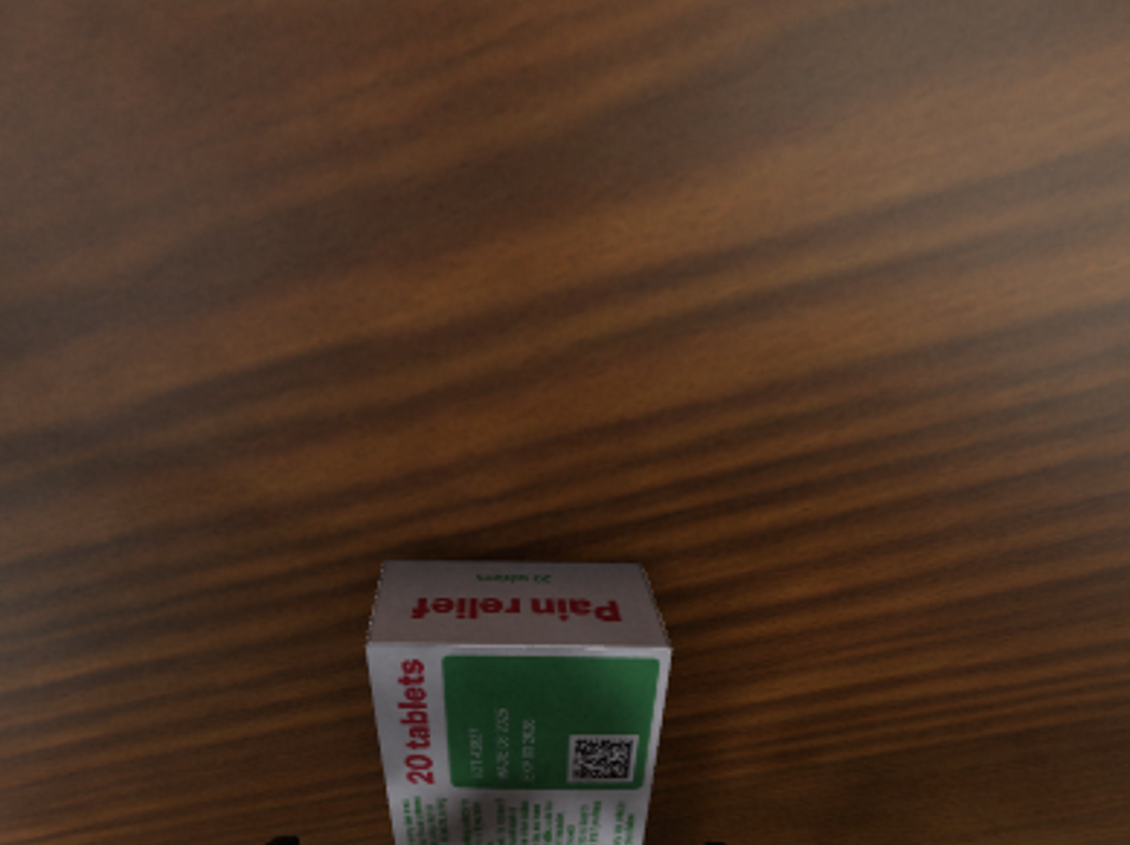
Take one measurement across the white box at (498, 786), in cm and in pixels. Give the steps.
True span ≈ 4.9 cm
Opposite edges: (386, 786), (650, 786)
Span in pixels = 650 - 386 = 264 px
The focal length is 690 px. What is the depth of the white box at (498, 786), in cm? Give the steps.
Distance = focal length * true span / span in pixels = 690 * 4.9 / 264 = 12.8 cm
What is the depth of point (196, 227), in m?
0.103
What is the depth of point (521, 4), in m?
0.088
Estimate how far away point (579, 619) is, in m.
0.116
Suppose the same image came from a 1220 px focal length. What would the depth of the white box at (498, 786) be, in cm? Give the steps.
Distance = focal length * true span / span in pixels = 1220 * 4.9 / 264 = 22.6 cm
